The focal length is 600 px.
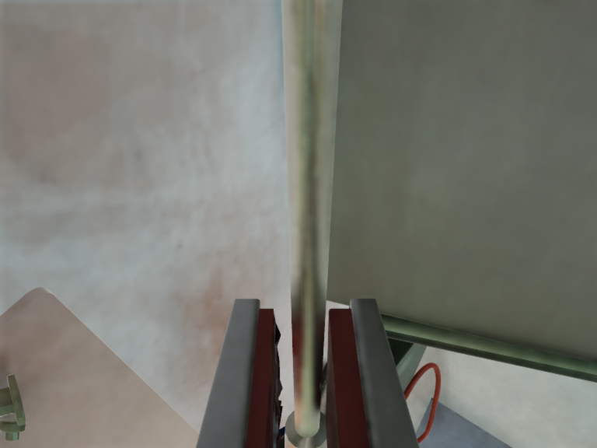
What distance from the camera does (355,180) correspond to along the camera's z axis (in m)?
0.143

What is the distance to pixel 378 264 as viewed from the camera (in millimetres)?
168

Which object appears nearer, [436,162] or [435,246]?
[436,162]

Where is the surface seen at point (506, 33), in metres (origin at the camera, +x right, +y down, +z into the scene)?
(0.035, -0.033, 0.102)

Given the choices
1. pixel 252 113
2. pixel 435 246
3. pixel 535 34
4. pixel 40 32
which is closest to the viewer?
pixel 40 32

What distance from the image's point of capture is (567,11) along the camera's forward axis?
9.6cm

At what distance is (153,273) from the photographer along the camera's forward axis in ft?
0.405

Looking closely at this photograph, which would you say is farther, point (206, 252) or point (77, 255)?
point (206, 252)

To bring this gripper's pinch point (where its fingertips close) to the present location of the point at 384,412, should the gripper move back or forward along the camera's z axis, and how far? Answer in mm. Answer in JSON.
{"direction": "back", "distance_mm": 23}

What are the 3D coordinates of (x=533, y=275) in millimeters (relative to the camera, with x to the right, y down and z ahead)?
(60, 13, 152)

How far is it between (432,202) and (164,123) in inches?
2.67

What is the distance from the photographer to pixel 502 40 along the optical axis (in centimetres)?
10.4

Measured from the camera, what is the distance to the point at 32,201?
8.8cm

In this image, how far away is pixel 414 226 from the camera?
0.150 metres

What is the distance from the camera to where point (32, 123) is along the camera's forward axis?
81mm

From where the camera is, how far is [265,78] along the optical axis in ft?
0.401

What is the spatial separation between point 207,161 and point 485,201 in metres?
0.063

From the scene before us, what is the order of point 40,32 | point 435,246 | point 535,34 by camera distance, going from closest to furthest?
point 40,32 < point 535,34 < point 435,246

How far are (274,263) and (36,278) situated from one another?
0.083m

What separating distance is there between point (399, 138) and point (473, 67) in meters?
0.024

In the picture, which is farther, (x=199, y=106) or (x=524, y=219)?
(x=524, y=219)

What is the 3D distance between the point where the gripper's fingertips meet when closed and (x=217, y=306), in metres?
0.072

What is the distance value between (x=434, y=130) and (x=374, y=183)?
0.023 metres

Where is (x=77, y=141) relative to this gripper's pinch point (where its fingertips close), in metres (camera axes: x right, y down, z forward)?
(-0.034, -0.033, 0.003)

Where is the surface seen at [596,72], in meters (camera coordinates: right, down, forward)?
(0.051, -0.026, 0.103)

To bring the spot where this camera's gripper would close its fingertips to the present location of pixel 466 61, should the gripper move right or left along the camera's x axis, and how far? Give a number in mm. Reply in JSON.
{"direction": "right", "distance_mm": 30}

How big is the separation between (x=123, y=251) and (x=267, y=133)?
0.042 m
